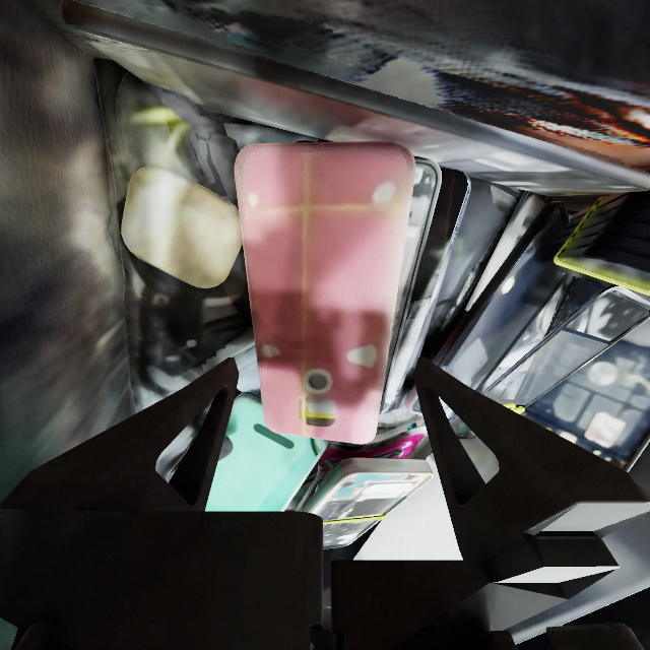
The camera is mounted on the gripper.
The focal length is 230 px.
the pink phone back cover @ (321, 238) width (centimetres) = 7.7
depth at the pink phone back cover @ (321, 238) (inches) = 4.2
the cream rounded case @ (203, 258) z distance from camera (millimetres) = 119
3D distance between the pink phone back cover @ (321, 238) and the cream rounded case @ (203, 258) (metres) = 0.063
